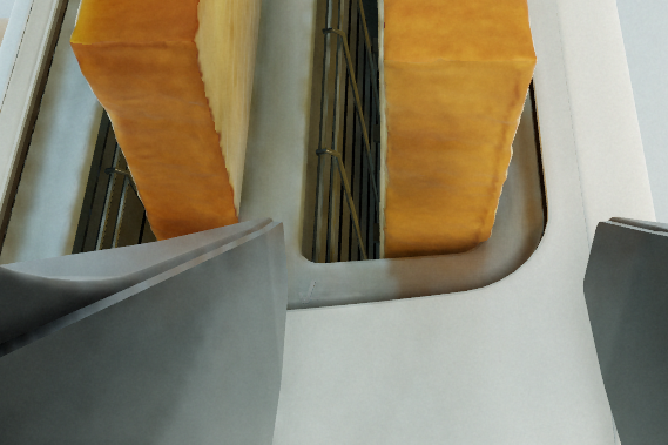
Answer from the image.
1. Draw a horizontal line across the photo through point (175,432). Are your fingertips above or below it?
above
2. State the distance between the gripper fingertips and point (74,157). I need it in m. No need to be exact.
0.09
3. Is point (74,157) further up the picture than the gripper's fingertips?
yes
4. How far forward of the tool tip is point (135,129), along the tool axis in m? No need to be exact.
0.03
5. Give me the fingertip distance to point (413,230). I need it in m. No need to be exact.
0.04
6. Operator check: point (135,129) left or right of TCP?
left
